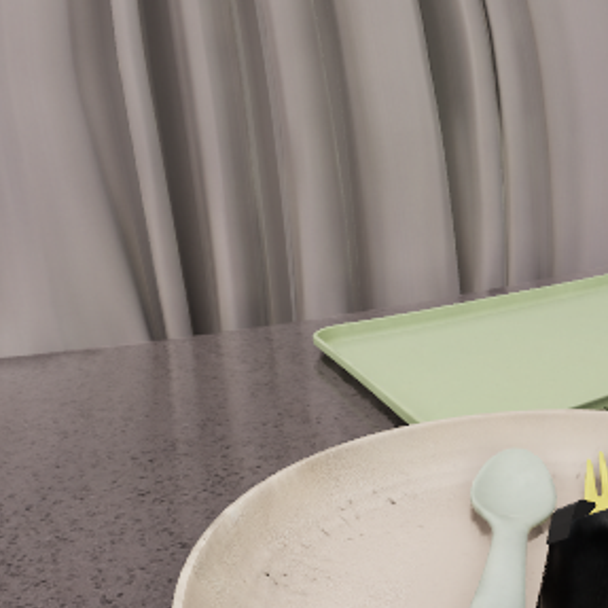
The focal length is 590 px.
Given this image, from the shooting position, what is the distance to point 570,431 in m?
0.226

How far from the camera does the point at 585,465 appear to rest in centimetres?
21.7

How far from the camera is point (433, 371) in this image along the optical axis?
398 mm

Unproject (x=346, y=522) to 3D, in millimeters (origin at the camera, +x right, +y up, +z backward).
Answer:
(18, -80, -209)

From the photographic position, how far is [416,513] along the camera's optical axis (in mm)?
215

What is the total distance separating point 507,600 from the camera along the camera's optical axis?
0.145 meters

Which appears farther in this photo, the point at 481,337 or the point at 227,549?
the point at 481,337

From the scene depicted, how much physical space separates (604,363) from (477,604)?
0.869 ft

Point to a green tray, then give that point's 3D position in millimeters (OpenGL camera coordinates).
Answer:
(562, 335), at (204, -28, -437)

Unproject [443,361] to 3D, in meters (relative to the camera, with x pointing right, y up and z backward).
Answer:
(0.101, -0.042, -0.419)

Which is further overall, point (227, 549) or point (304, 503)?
point (304, 503)

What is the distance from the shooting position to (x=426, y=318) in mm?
529

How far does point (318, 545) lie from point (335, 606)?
0.033 m

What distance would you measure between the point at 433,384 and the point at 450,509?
16.2 centimetres

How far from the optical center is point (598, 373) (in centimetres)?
34.4

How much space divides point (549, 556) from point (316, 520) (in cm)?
14.0

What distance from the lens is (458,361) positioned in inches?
16.31
